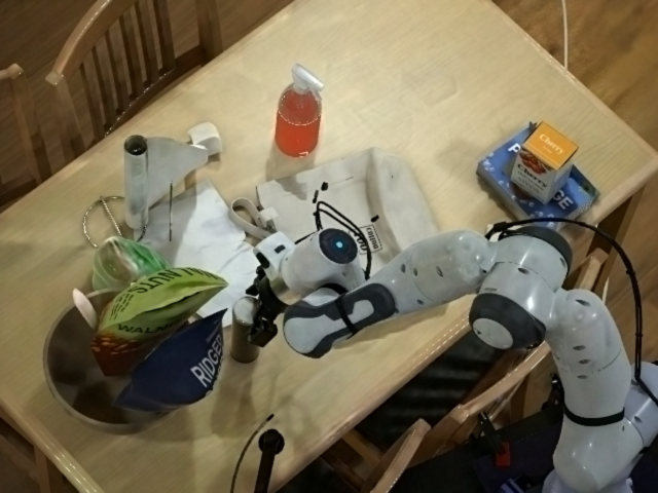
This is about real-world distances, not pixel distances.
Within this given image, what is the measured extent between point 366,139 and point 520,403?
0.784m

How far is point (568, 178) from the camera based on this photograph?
412.8cm

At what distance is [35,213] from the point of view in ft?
13.393

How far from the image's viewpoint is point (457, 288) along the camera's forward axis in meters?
3.353

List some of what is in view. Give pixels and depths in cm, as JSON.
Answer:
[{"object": "blue box", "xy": [565, 203], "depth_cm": 412.0}, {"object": "dark blue bag", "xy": [173, 363], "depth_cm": 367.9}, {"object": "green pouch bag", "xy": [128, 329], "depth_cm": 374.2}, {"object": "white box", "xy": [537, 158], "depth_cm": 401.5}, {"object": "chair", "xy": [72, 60], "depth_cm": 414.1}]

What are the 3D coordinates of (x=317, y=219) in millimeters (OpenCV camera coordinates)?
(-21, -48, 3799)

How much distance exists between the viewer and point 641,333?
11.366 feet

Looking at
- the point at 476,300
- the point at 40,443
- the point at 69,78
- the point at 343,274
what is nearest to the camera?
the point at 476,300

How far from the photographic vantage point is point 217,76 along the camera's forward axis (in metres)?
4.252

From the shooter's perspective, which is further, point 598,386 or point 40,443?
point 40,443

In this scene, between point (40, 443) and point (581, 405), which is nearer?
point (581, 405)

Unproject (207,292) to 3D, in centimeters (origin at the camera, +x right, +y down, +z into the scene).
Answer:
(-21.0, 7.9, 369.6)

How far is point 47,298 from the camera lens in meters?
4.001

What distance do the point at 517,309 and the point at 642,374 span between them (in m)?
0.341

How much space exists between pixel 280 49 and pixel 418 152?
14.02 inches

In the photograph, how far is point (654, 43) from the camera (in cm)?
526.8

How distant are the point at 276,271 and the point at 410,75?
77.1 cm

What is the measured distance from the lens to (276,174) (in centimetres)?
415.8
